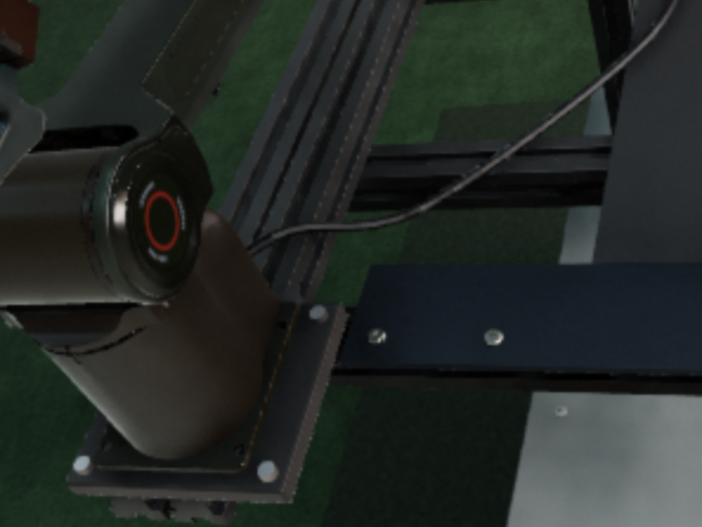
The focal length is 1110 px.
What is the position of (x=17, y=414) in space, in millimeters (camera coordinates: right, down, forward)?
(-512, 236, 1788)

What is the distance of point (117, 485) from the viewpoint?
0.532 metres

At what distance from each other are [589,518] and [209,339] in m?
0.436

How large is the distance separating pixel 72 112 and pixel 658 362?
0.896 ft

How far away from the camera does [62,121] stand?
47.2cm

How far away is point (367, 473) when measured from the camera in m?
1.494

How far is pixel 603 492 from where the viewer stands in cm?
82.7

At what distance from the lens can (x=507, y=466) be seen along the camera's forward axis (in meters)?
1.430

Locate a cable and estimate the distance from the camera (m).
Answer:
(459,185), 0.639 m

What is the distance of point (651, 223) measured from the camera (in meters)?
0.581

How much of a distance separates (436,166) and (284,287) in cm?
13.5

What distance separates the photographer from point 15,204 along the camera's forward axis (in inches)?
16.89

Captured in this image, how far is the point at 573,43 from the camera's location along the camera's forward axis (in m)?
1.998

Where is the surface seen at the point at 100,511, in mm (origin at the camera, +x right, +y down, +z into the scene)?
(-348, 349, 1601)
